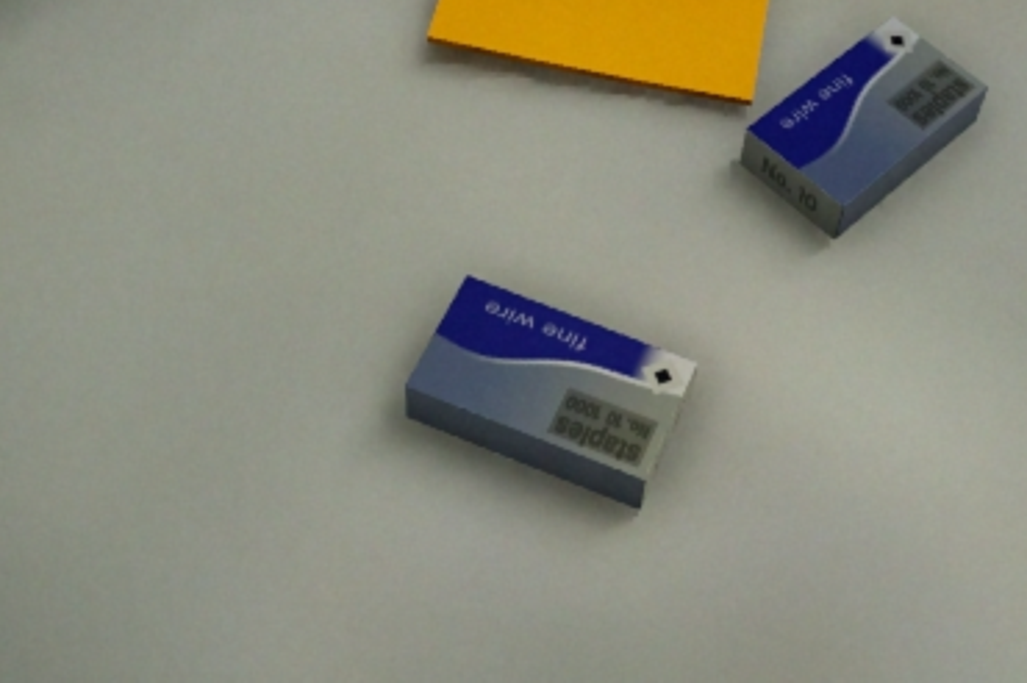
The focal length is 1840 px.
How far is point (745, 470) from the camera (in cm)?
36.9
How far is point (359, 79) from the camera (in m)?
0.422
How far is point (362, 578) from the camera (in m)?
0.349
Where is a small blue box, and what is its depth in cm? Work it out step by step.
Location: (595, 406)
Edges: (429, 341), (671, 437)
Size in the image = √((671 − 429)² + (437 − 341)²) = 260 px
Real size ≈ 5.2 cm
Distance = focal length × real size / size in the image = 1840 × 5.2 / 260 = 36.8 cm
